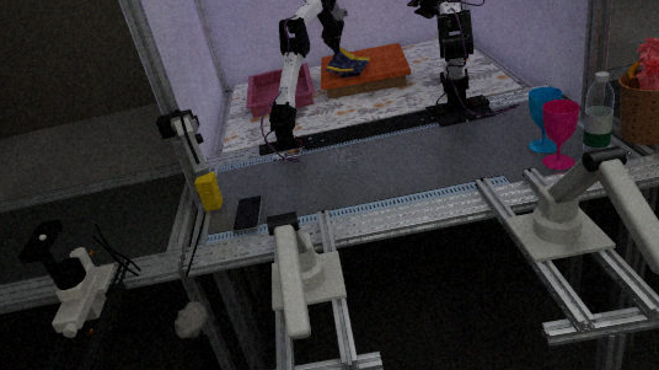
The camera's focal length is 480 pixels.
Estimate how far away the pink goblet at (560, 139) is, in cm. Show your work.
Real span ~ 18.3 cm
Edge pixels: (560, 99), (560, 169)
Span in the image = 169 - 99 = 70 px
Depth = focal length * real span / span in the image = 480 * 18.3 / 70 = 125.5 cm
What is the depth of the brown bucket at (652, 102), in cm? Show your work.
Real span ~ 26.5 cm
Edge pixels: (644, 43), (644, 145)
Span in the image = 145 - 43 = 102 px
Depth = focal length * real span / span in the image = 480 * 26.5 / 102 = 124.7 cm
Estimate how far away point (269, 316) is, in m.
2.06
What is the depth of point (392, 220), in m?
1.25
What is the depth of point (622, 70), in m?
1.66
